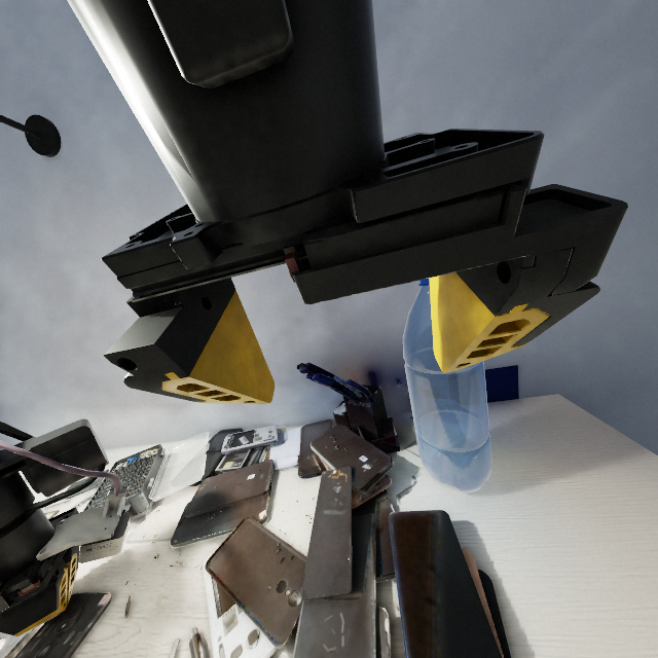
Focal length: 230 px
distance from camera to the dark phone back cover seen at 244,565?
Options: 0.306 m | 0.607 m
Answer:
0.306 m
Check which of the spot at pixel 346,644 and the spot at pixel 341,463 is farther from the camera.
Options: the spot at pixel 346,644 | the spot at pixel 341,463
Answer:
the spot at pixel 341,463
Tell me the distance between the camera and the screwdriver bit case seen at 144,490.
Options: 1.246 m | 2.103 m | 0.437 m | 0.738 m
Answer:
0.437 m
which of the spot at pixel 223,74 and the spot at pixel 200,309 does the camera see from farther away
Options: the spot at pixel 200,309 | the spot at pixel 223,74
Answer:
the spot at pixel 200,309
